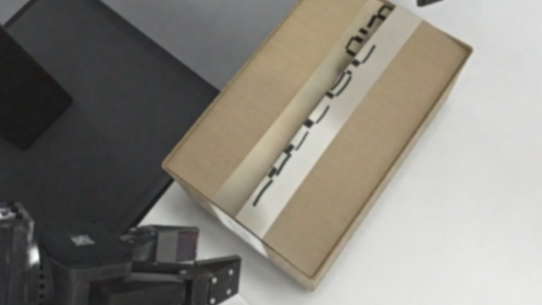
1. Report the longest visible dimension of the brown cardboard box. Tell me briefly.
Around 0.223 m long.
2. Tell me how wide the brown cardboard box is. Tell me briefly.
0.145 m or so.
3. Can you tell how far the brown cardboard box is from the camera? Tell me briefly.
Somewhere near 0.455 m.
